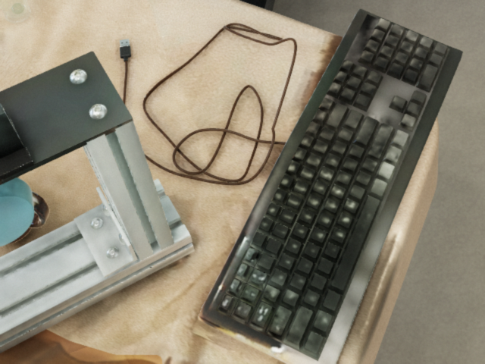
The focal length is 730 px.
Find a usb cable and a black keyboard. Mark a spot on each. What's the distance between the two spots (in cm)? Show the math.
Usb cable: pixel (187, 159), depth ≈ 84.4 cm
Black keyboard: pixel (276, 274), depth ≈ 74.3 cm
Offset in the image plane ≈ 15.6 cm
Depth offset = 84.4 − 74.3 = 10.1 cm
Total distance = √(offset in the image plane² + depth offset²) = √(15.6² + 10.1²) = 18.6 cm
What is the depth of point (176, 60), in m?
0.927
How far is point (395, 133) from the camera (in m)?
0.838
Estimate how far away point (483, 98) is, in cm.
180.3
